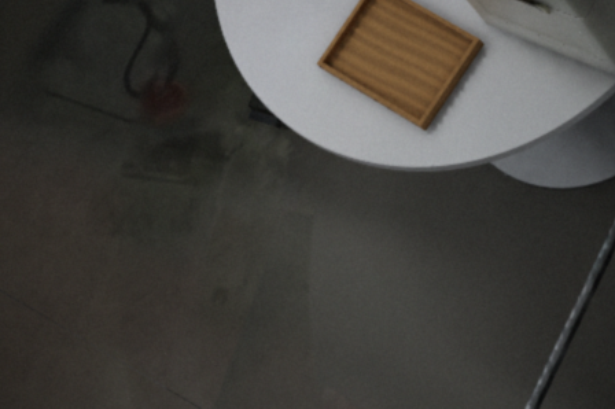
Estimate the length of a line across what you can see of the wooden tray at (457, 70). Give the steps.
True size ~ 16.3 cm
Endpoints: (423, 121), (477, 42)
Size in pixels = sqrt((477 - 423)**2 + (121 - 42)**2) = 96 px
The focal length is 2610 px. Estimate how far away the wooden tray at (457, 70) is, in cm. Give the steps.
Distance = focal length * true size / size in pixels = 2610 * 16.3 / 96 = 443.2 cm
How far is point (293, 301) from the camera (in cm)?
527.2
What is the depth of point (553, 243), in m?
5.099
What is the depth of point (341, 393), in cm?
516.5
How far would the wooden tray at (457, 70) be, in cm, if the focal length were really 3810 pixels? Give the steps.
Distance = focal length * true size / size in pixels = 3810 * 16.3 / 96 = 646.9 cm
